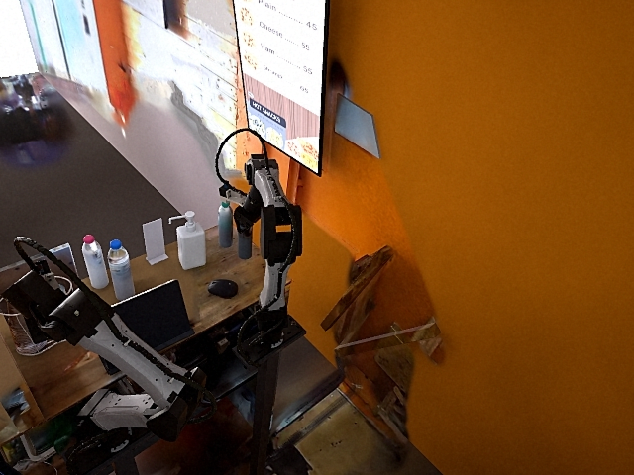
Looking through the camera, the white sign stand near (156, 254) is about 5.0 ft away.
The front-to-back separation from the spot at (90, 428) back to the spot at (185, 328) is 1.1 ft.
Between the white sign stand near (156, 254) and the black mouse near (217, 288), the distance is 0.9 ft.
Relative to the spot at (137, 386), the spot at (367, 128) is further back by 1.0 ft.
